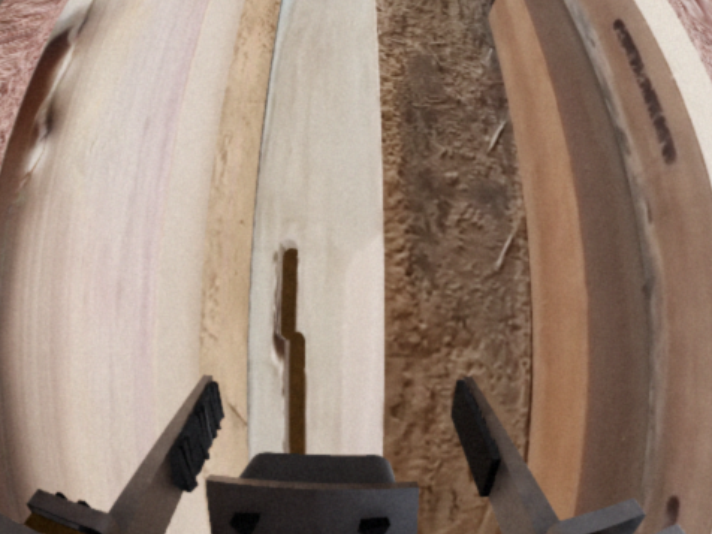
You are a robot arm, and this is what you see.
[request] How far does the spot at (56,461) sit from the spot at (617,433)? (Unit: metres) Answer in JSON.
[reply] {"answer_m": 0.37}
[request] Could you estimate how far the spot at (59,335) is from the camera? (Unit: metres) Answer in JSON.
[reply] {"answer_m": 0.19}
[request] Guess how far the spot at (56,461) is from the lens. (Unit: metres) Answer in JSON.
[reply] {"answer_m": 0.17}
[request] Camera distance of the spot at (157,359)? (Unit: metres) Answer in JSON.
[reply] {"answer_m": 0.19}
